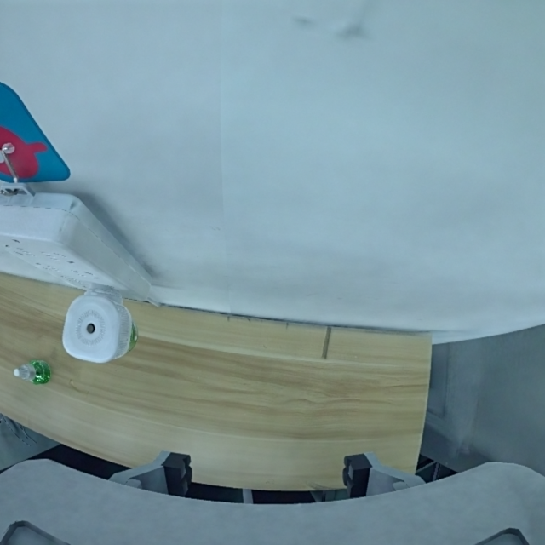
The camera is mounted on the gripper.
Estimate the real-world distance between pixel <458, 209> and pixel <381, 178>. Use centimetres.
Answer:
5.0 cm
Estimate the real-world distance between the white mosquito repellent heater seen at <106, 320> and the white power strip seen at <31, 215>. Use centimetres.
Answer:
11.1 cm
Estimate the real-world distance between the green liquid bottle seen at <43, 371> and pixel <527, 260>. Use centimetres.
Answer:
66.7 cm
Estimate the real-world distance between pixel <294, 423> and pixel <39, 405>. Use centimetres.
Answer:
48.4 cm
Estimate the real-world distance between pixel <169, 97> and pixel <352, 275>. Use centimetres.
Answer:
19.3 cm
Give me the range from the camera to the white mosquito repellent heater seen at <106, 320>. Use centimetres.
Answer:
19.6 cm
